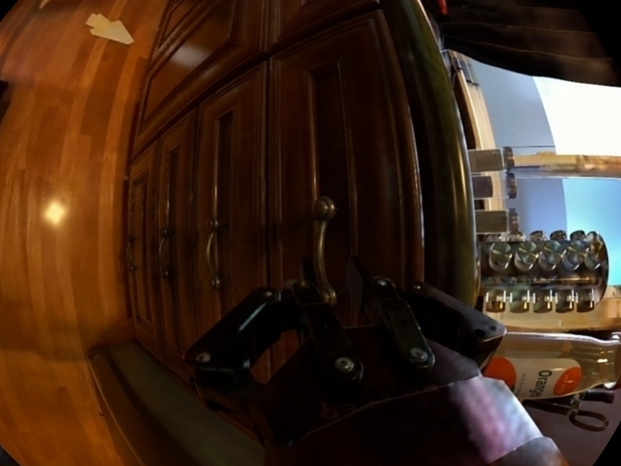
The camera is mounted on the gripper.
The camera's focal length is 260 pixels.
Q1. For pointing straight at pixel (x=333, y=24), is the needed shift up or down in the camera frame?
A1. up

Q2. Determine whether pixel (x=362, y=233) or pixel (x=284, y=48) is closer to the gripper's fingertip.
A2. pixel (x=362, y=233)

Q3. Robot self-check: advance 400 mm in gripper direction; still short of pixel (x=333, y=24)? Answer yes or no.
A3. no

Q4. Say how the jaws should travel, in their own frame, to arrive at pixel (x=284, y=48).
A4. left: 27 mm, up: 228 mm, forward: 191 mm

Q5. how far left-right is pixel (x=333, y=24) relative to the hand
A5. right: 31 mm

